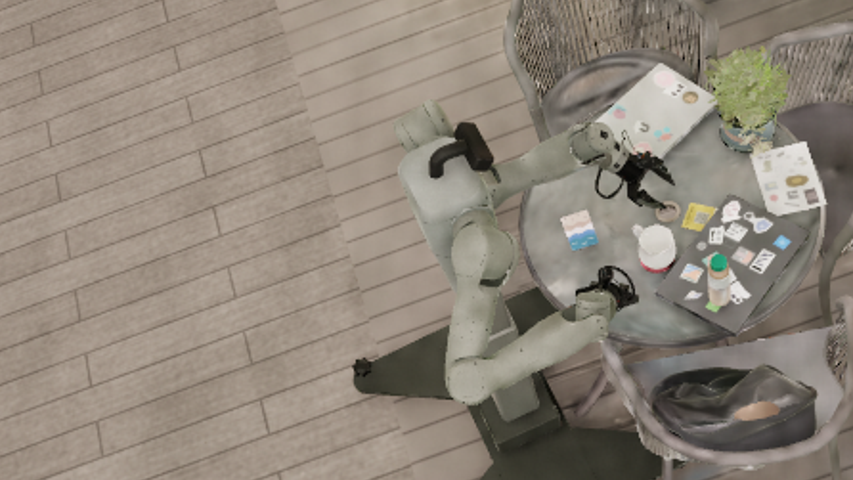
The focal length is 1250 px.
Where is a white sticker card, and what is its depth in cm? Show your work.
Location: (798, 192)
Endpoints: (761, 187), (814, 171)
Size in the image = sqrt((814 - 761)**2 + (187 - 171)**2) = 55 px
Real size ~ 14.5 cm
Depth = focal length * real size / size in the image = 1250 * 14.5 / 55 = 329.5 cm
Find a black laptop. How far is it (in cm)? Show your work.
Location: (739, 230)
Endpoints: (696, 236), (770, 290)
Size in the image = sqrt((770 - 696)**2 + (290 - 236)**2) = 92 px
Real size ~ 24.7 cm
Depth = focal length * real size / size in the image = 1250 * 24.7 / 92 = 335.6 cm
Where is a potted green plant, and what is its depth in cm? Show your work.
Location: (756, 132)
Endpoints: (739, 50), (768, 150)
Size in the image = sqrt((768 - 739)**2 + (150 - 50)**2) = 104 px
Real size ~ 27.4 cm
Depth = focal length * real size / size in the image = 1250 * 27.4 / 104 = 329.3 cm
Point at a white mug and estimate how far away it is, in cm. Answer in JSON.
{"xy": [655, 257], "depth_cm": 319.3}
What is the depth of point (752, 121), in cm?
322.5
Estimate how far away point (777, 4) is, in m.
4.525
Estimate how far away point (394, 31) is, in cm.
481.1
